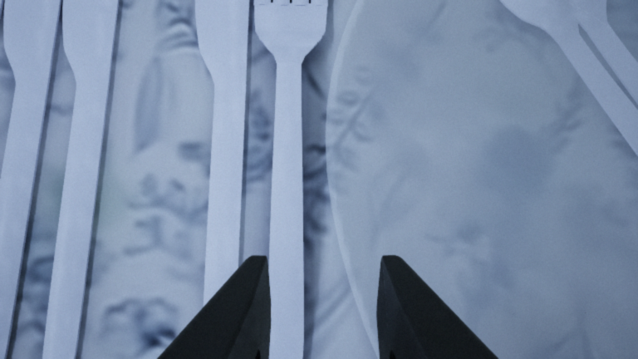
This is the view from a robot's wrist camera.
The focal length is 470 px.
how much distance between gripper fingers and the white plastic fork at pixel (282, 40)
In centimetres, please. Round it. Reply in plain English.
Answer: The white plastic fork at pixel (282, 40) sits 10 centimetres from the gripper's fingertips.
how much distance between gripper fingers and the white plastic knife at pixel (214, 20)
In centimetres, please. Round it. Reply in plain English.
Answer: The white plastic knife at pixel (214, 20) sits 12 centimetres from the gripper's fingertips.
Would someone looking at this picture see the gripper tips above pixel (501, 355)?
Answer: Yes.
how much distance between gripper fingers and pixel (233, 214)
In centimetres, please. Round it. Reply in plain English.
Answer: Pixel (233, 214) sits 7 centimetres from the gripper's fingertips.
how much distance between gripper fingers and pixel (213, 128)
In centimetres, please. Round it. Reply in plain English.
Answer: Pixel (213, 128) sits 9 centimetres from the gripper's fingertips.
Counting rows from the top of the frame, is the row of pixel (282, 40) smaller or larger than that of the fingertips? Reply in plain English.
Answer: The row number is smaller for pixel (282, 40).
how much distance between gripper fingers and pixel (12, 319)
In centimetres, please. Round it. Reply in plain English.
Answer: Pixel (12, 319) sits 11 centimetres from the gripper's fingertips.
